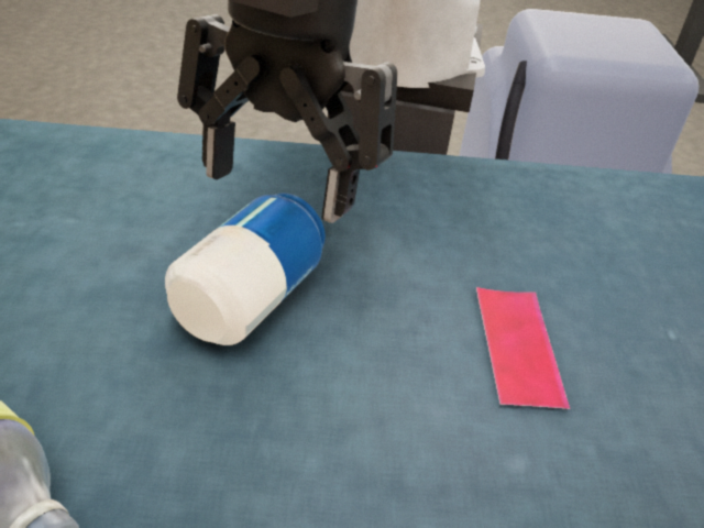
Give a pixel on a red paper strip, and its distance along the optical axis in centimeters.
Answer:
(524, 361), 46.7 centimeters

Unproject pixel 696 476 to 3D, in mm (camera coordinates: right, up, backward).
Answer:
(205, -127, -411)

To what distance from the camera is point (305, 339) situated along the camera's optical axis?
1.541 feet

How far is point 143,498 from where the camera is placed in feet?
1.212

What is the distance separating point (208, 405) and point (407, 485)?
0.129m

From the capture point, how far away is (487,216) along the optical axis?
1.975 feet

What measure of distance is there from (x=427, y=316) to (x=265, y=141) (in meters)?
0.269

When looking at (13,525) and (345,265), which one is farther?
(345,265)

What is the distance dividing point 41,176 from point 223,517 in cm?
36.5

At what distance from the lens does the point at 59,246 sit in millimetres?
522

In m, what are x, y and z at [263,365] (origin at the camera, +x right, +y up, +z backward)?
(-0.058, -0.066, -0.448)

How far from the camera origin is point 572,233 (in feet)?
1.944

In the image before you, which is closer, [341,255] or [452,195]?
[341,255]

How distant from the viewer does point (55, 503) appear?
1.047 feet

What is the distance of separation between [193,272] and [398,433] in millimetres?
159

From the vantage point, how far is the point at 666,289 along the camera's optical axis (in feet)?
1.786

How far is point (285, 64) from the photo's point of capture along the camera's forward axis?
16.22 inches

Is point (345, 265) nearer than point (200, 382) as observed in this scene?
No
